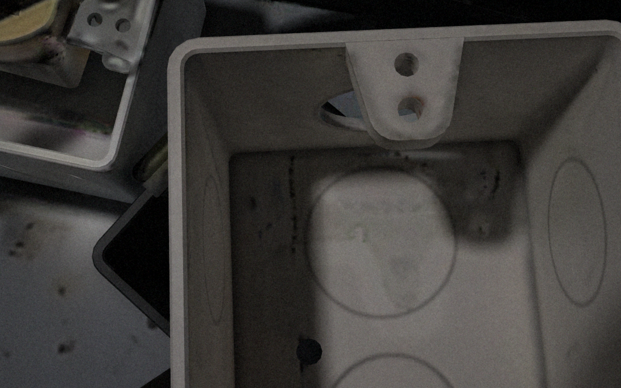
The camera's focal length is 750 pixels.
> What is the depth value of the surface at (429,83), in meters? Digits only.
0.092
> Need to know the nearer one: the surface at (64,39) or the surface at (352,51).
surface at (352,51)
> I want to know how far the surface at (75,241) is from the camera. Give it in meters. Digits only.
0.192
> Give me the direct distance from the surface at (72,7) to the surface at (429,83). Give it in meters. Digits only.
0.091
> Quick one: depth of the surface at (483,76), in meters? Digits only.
0.106
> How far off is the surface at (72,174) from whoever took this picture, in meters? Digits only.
0.160
